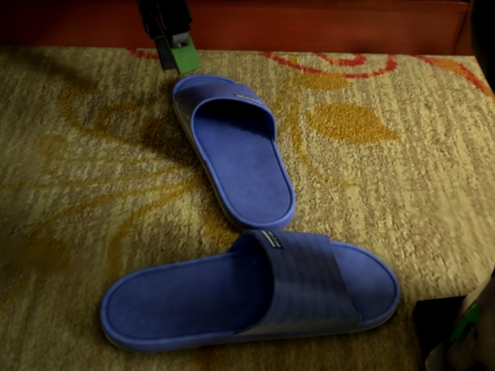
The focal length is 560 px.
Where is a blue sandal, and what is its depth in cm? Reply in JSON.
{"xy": [206, 108], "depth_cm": 68.3}
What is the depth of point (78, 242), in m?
0.541
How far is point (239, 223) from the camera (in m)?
0.560
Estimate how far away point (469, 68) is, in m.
0.818
